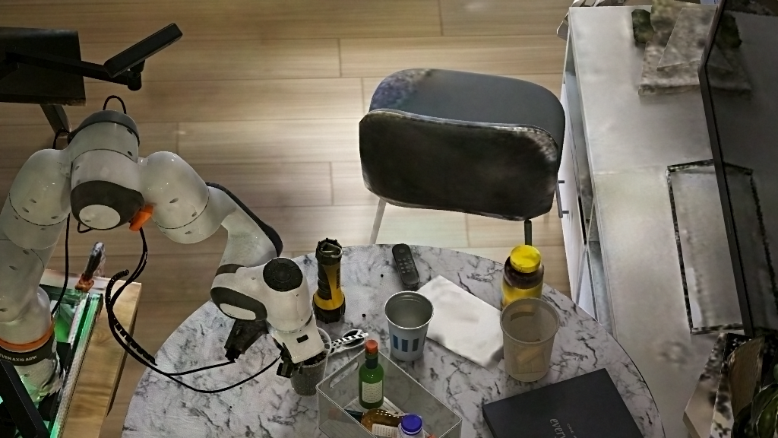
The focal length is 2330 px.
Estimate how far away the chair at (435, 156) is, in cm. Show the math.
Real size ≈ 45.7 cm
Opposite edges: (360, 156), (561, 158)
Size in pixels = √((561 − 360)² + (158 − 156)²) = 201 px
Distance = focal length × real size / size in pixels = 2330 × 45.7 / 201 = 529.8 cm
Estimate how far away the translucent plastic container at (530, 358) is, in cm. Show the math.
Real size ≈ 16.9 cm
Opposite edges: (529, 297), (529, 381)
Size in pixels = 381 − 297 = 84 px
Distance = focal length × real size / size in pixels = 2330 × 16.9 / 84 = 468.8 cm
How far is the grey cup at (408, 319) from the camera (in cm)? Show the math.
Real size ≈ 14.2 cm
Opposite edges: (408, 291), (408, 361)
Size in pixels = 361 − 291 = 70 px
Distance = focal length × real size / size in pixels = 2330 × 14.2 / 70 = 472.7 cm
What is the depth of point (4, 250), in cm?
412.5
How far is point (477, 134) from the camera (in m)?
4.982
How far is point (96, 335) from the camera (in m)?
4.568
